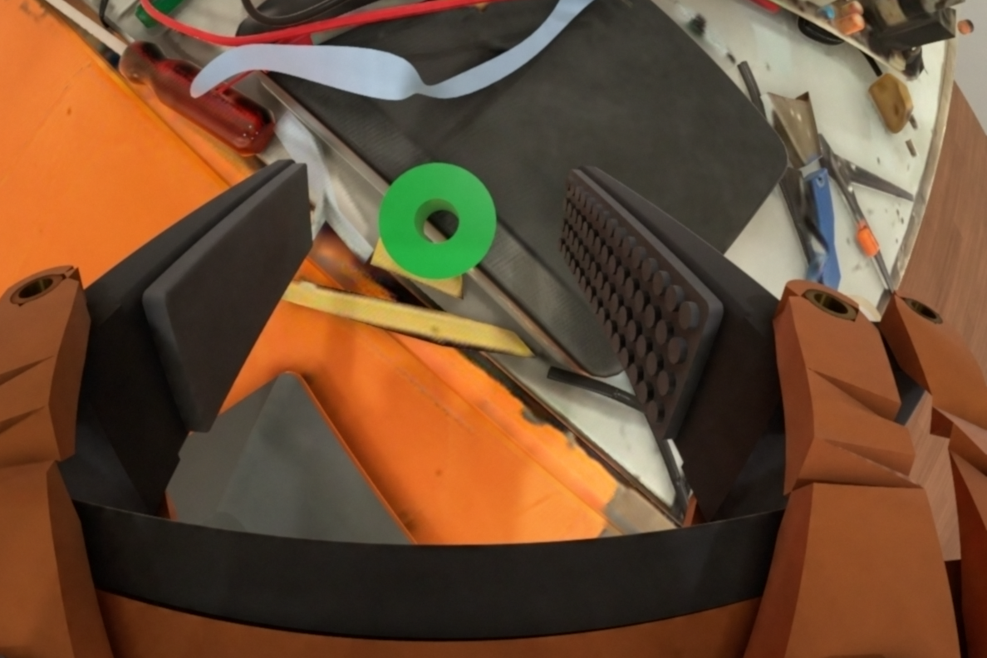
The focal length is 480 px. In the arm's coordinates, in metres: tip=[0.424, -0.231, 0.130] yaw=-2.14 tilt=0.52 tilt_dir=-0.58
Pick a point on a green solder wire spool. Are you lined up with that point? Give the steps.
Green solder wire spool: pixel (397, 214)
Going straight down, the gripper lands at: (432, 251)
Offset right in the picture ≈ -0.011 m
Offset up in the picture ≈ 0.002 m
Picture right, in the arm's axes = (cos(yaw), sin(yaw)) = (cos(-2.14), sin(-2.14)) = (-0.539, -0.842)
Picture up, in the arm's axes = (-sin(yaw), cos(yaw)) = (0.842, -0.539)
Move = offset right * picture right + offset up * picture up = -0.011 * (-0.539, -0.842) + 0.002 * (0.842, -0.539) = (0.008, 0.008) m
New position = tip + move = (0.424, -0.231) + (0.008, 0.008) = (0.432, -0.223) m
Length of the move = sqrt(0.008^2 + 0.008^2) = 0.011 m
Lined up (within 0.02 m)? 0.011 < 0.02, so yes
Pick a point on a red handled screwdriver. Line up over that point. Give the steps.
Red handled screwdriver: pixel (250, 132)
Going straight down, the gripper lands at: (432, 251)
Offset right in the picture ≈ -0.080 m
Offset up in the picture ≈ 0.049 m
Picture right, in the arm's axes = (cos(yaw), sin(yaw)) = (cos(-2.14), sin(-2.14)) = (-0.539, -0.842)
Picture up, in the arm's axes = (-sin(yaw), cos(yaw)) = (0.842, -0.539)
Move = offset right * picture right + offset up * picture up = -0.080 * (-0.539, -0.842) + 0.049 * (0.842, -0.539) = (0.084, 0.041) m
New position = tip + move = (0.424, -0.231) + (0.084, 0.041) = (0.508, -0.190) m
Length of the move = sqrt(0.084^2 + 0.041^2) = 0.093 m
Lined up before the move (within 0.02 m)? 0.093 >= 0.02, so no
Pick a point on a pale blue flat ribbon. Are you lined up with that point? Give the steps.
Pale blue flat ribbon: pixel (329, 60)
Going straight down, the gripper lands at: (432, 251)
Offset right in the picture ≈ -0.030 m
Offset up in the picture ≈ 0.039 m
Picture right, in the arm's axes = (cos(yaw), sin(yaw)) = (cos(-2.14), sin(-2.14)) = (-0.539, -0.842)
Picture up, in the arm's axes = (-sin(yaw), cos(yaw)) = (0.842, -0.539)
Move = offset right * picture right + offset up * picture up = -0.030 * (-0.539, -0.842) + 0.039 * (0.842, -0.539) = (0.049, 0.004) m
New position = tip + move = (0.424, -0.231) + (0.049, 0.004) = (0.473, -0.227) m
Length of the move = sqrt(0.049^2 + 0.004^2) = 0.049 m
Lined up (within 0.02 m)? 0.049 >= 0.02, so no
